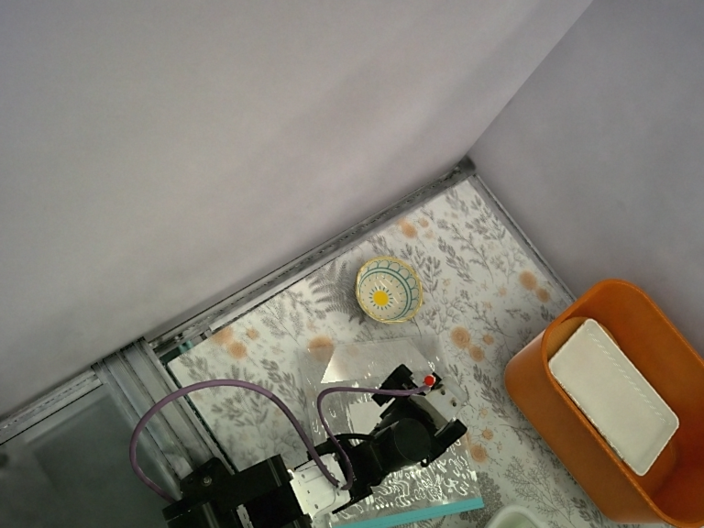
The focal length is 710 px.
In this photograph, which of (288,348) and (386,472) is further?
(288,348)

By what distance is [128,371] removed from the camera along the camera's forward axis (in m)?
1.10

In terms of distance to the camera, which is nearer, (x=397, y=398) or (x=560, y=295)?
(x=397, y=398)

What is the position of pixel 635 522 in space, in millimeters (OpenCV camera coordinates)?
(467, 425, 1165)

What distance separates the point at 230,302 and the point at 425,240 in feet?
1.27

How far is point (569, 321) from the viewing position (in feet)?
4.22

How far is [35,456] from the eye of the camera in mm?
1000

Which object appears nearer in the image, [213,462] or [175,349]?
[213,462]

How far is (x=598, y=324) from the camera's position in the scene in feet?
4.20

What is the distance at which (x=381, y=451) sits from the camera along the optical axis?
0.90m

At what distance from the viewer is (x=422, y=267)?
1.32 metres

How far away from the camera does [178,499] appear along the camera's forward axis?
1035mm

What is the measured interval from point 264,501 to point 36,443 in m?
0.46

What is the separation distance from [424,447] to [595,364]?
0.51 m

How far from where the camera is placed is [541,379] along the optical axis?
1.14m

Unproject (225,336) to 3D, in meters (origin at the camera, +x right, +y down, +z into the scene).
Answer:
(-0.205, 0.118, 1.151)

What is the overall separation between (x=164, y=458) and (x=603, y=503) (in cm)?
72.6
